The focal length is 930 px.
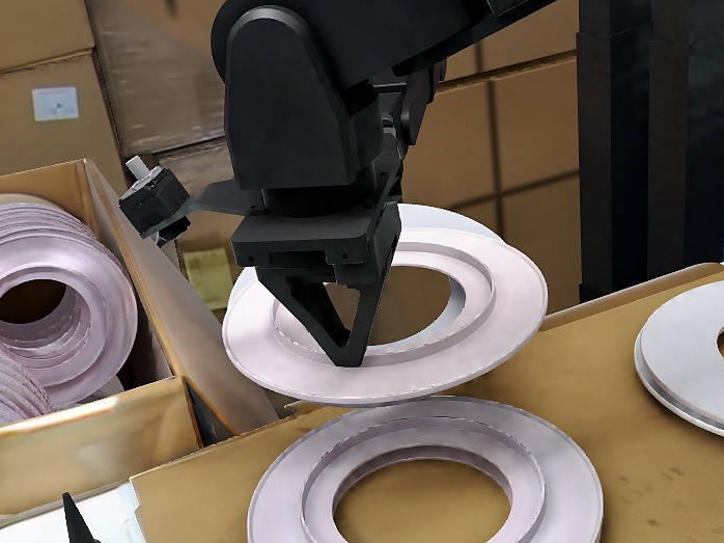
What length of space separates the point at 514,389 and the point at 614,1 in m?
0.516

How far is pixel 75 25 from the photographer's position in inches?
55.44

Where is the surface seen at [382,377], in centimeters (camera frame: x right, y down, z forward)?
(1.1, 5.7, 49.8)

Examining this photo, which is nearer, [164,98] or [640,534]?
[640,534]

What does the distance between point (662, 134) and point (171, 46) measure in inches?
35.72

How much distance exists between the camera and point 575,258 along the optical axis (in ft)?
6.776

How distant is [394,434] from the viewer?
57.8 centimetres

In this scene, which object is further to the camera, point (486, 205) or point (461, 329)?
point (486, 205)

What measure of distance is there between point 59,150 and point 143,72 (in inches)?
8.13

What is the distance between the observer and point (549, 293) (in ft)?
6.804

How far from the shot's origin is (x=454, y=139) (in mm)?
1841

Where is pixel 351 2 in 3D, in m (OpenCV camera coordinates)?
(-0.005, -0.111, 0.386)

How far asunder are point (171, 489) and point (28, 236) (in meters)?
0.442

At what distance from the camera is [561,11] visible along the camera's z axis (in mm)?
1846

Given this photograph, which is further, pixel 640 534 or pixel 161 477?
pixel 161 477

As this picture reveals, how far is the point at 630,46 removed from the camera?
3.271 feet

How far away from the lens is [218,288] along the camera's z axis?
1.764 meters
